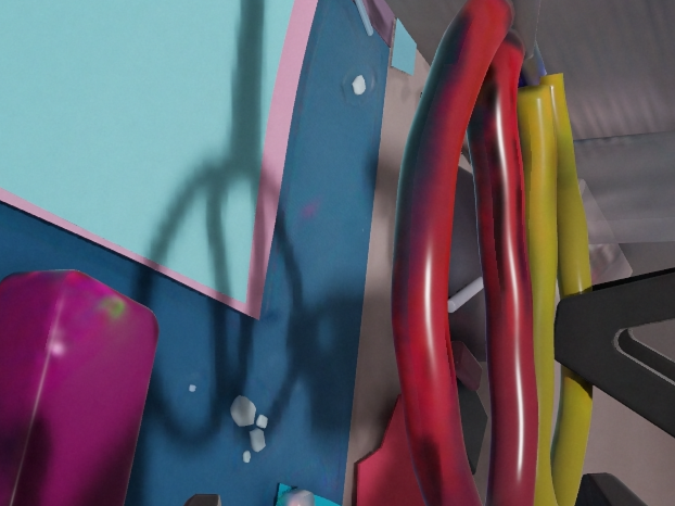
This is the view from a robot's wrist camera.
Query: Give the depth of the magenta block at (36,357) relative to the camera. Measure in millimetres. Digits only.
Result: 221
Query: What's the distance to the pink paper sheet at (288,55) from the camera position (millimetres)? Digits only.
Result: 387
Query: So how far is the pink paper sheet at (288,55) from the magenta block at (36,357) (millimetres)? Digits only.
Result: 212
Query: For my depth test, please say which of point (407,299) and the scissors at (533,126) is the farther object.
Result: scissors at (533,126)
Query: What's the camera depth reading for point (658,384) (millimetres)? Digits only.
Result: 186
Query: Let me know the depth of point (510,205). Measure in millimetres. Digits only.
Result: 154
Query: Distance from the scissors at (533,126) to point (177,244) (millimetres)? Digits only.
Result: 165
